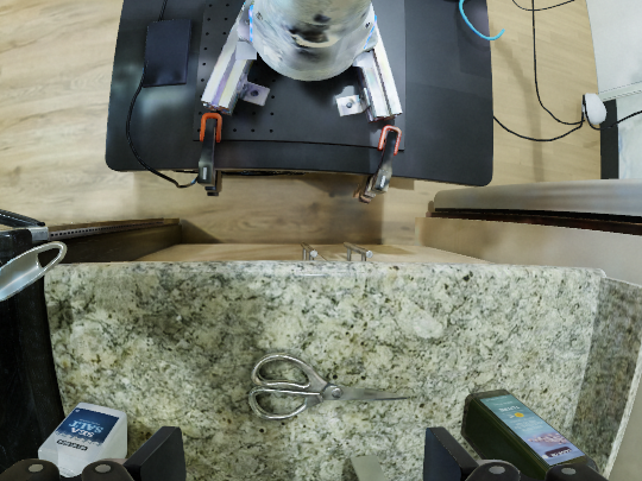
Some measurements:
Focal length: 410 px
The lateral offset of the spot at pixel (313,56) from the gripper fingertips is 0.4 cm to the right.
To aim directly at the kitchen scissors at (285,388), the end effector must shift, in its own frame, down.
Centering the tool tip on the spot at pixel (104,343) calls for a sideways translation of 25.9 cm to the left.
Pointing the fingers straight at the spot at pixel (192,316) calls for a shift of 14.0 cm to the left and 2.0 cm up.
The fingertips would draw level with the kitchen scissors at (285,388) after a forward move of 34.4 cm.
